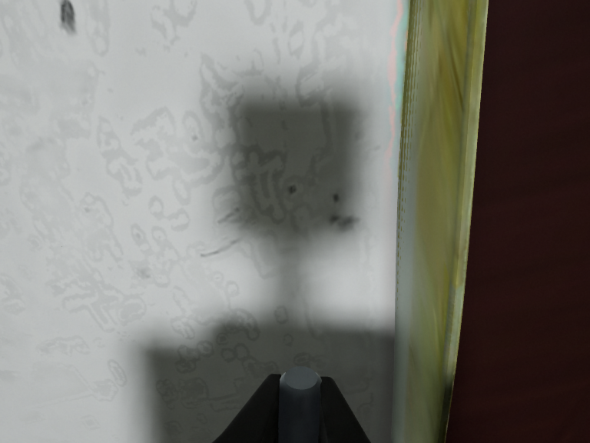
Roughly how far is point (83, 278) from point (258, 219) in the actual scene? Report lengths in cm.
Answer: It comes to 6.0 cm.
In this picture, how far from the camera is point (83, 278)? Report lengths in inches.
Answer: Estimated at 5.2 in.
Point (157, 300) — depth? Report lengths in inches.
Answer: The camera is 5.3 in from point (157, 300).
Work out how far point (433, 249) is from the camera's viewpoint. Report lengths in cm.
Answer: About 9.8 cm.
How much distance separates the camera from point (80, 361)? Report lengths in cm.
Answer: The camera is 14.2 cm from point (80, 361).
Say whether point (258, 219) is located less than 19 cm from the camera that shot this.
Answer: Yes.
